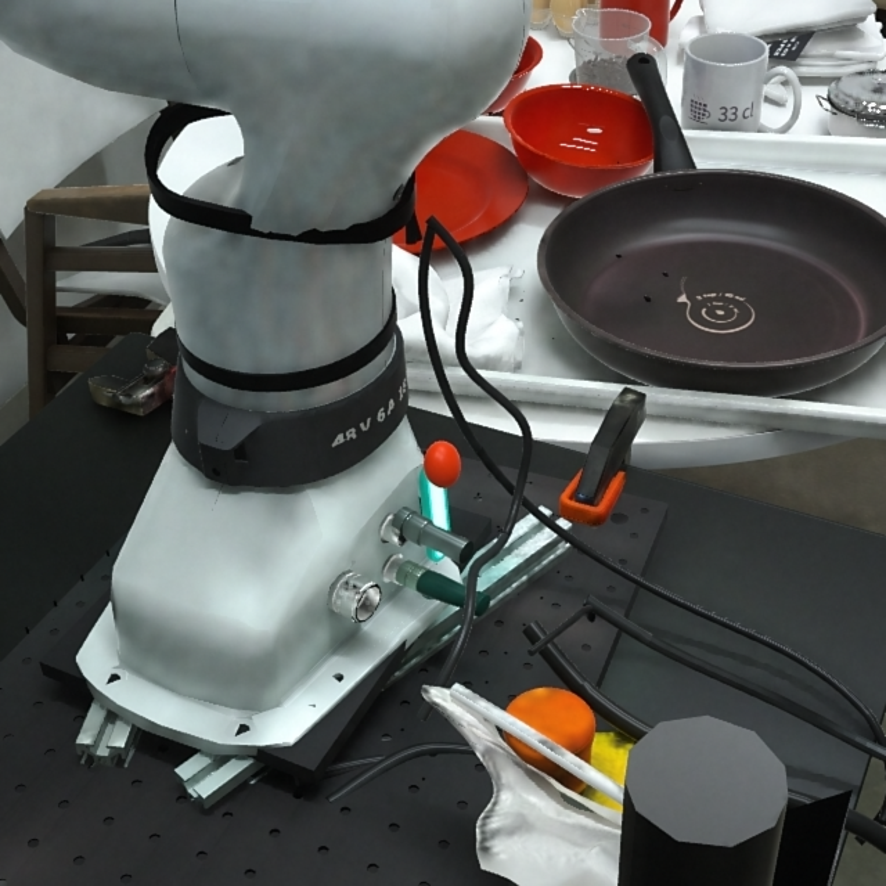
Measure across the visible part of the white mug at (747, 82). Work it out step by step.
Real span ≈ 11.4 cm
Edges: (682, 79), (800, 85)
Apparent span = √((800 - 682)² + (85 - 79)²) = 118 px
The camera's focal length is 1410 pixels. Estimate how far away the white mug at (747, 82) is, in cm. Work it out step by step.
Depth = focal length × real span / apparent span = 1410 × 11.4 / 118 = 136.2 cm
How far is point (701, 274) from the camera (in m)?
1.242
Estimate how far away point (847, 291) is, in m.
1.212
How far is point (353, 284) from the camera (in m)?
0.661
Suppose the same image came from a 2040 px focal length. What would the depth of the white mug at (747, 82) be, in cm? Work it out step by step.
Depth = focal length × real span / apparent span = 2040 × 11.4 / 118 = 197.1 cm
